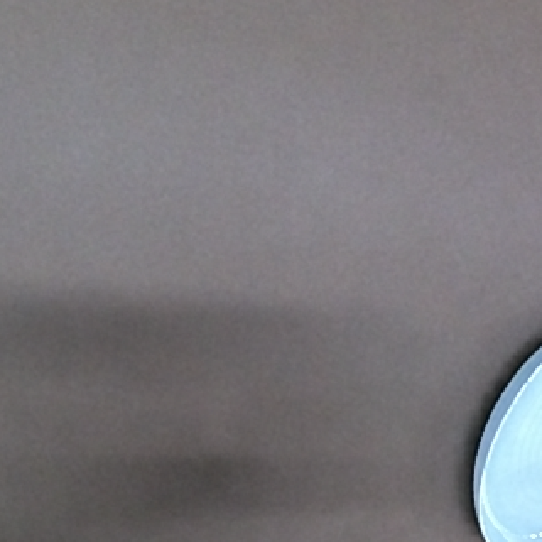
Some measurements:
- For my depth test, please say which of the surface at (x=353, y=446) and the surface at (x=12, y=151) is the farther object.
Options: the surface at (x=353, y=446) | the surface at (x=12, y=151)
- the surface at (x=353, y=446)
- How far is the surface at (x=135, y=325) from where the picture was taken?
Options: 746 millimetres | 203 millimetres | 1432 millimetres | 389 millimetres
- 203 millimetres
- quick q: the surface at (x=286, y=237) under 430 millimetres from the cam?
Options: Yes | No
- Yes
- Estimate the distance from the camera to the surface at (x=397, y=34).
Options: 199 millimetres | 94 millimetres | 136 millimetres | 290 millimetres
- 199 millimetres
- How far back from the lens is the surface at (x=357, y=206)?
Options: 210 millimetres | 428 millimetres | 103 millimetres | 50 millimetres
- 210 millimetres
